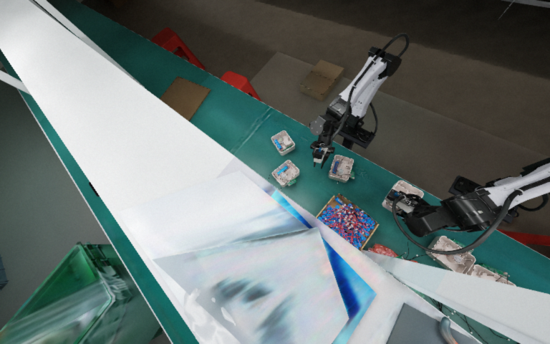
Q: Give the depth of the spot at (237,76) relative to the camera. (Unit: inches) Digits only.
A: 67.4
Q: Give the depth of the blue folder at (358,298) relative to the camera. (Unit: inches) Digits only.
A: 15.2
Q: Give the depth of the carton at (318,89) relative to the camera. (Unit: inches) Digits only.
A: 76.2
